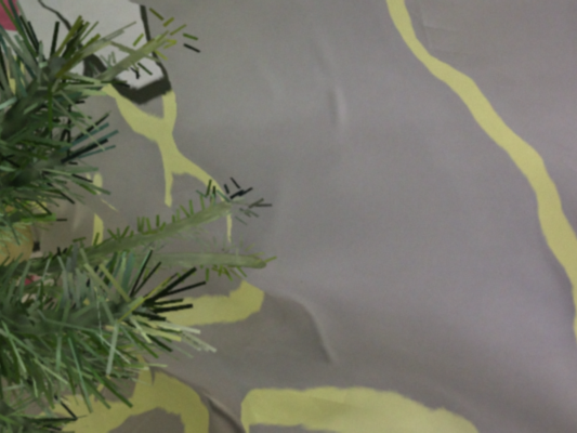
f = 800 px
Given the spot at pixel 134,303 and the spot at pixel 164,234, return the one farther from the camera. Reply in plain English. Comparing the spot at pixel 164,234 and the spot at pixel 134,303, the more distant object is the spot at pixel 164,234.
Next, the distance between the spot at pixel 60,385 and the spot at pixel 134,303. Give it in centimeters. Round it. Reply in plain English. In the real scene, the spot at pixel 60,385 and the spot at pixel 134,303 are separated by 8cm, point to point.
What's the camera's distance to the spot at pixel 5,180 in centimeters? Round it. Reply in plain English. The spot at pixel 5,180 lies at roughly 24cm from the camera.
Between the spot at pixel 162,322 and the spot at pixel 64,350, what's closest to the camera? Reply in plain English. In this photo, of the spot at pixel 162,322 and the spot at pixel 64,350, the one closer to the camera is the spot at pixel 162,322.
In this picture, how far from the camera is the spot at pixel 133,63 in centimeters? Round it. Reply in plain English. The depth of the spot at pixel 133,63 is 25cm.
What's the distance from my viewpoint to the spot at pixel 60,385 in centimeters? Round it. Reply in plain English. Relative to the camera, the spot at pixel 60,385 sits at a depth of 27cm.
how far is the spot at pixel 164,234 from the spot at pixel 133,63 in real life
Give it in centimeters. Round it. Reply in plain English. From the spot at pixel 133,63 to the spot at pixel 164,234 it is 6cm.
